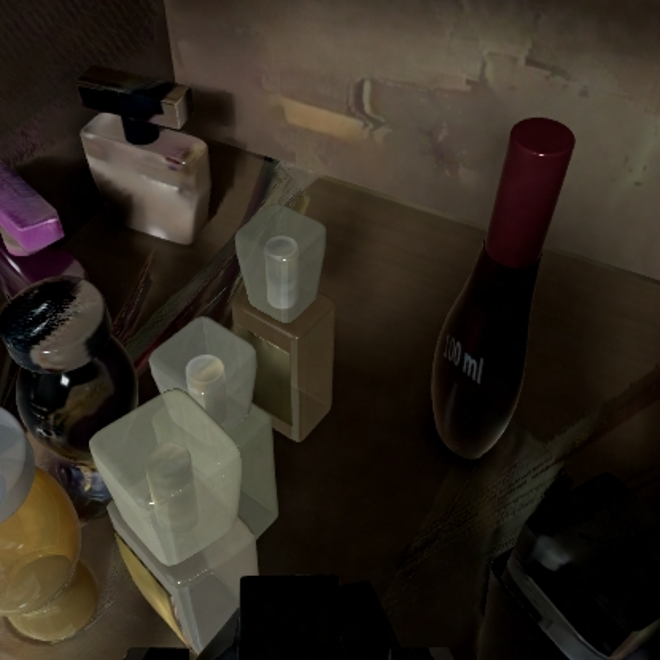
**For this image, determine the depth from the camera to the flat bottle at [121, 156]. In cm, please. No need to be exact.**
50 cm from the camera.

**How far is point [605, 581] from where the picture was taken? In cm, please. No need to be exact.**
I'd say 23 cm.

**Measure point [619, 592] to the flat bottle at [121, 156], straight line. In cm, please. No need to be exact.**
Just about 39 cm.

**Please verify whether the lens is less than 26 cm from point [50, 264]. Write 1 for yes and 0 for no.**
0

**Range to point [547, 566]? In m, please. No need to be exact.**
Estimated at 0.24 m.

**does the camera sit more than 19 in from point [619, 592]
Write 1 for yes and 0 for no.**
0

